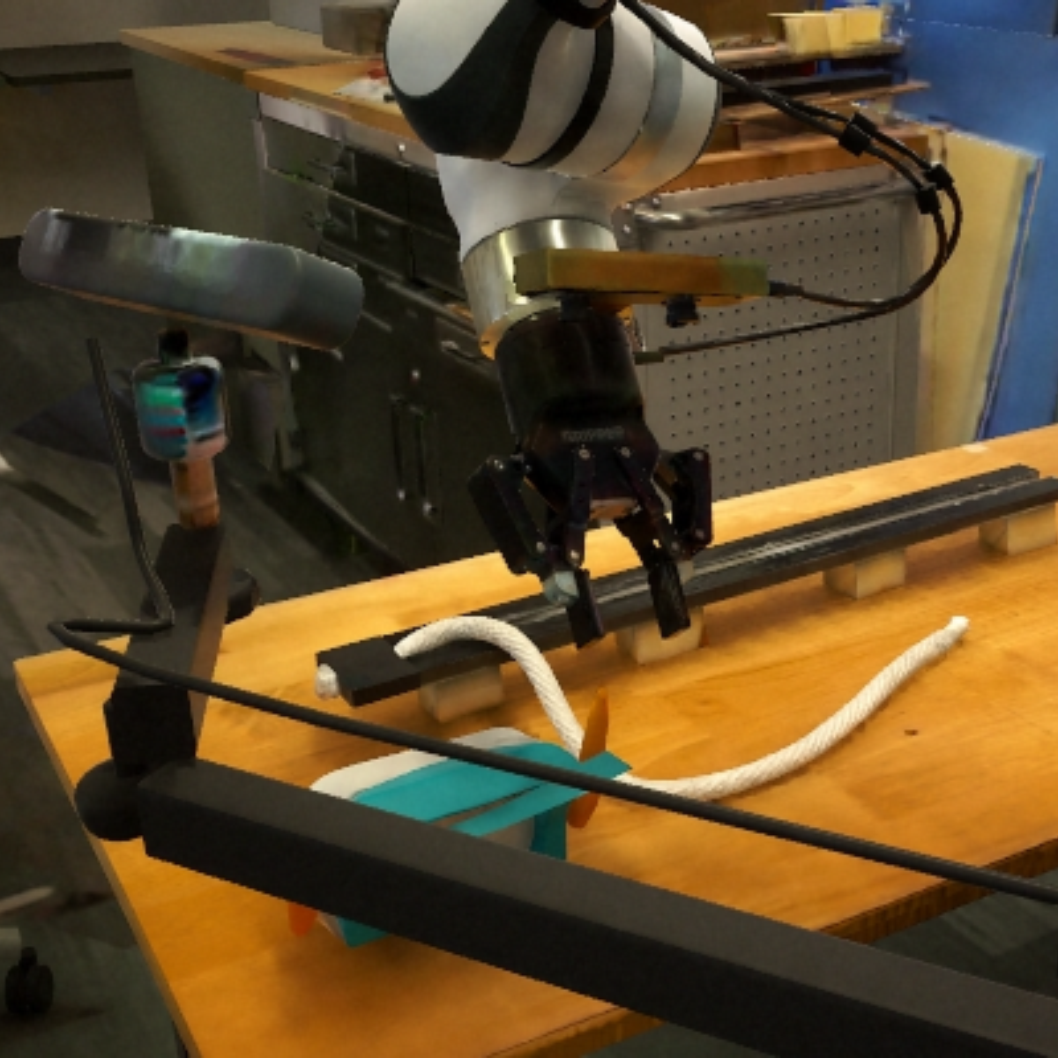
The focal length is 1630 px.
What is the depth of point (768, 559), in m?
1.284
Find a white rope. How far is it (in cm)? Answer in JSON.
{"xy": [741, 778], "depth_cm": 106.5}
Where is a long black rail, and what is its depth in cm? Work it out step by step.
Position in the image: (863, 559)
Edge pixels: (826, 516), (850, 597)
Size in pixels = √((850 − 826)² + (597 − 516)²) = 84 px
True size ≈ 7.0 cm
Depth = focal length × true size ÷ size in pixels = 1630 × 7.0 ÷ 84 = 135.8 cm
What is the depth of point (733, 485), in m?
2.222
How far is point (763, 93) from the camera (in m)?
0.819
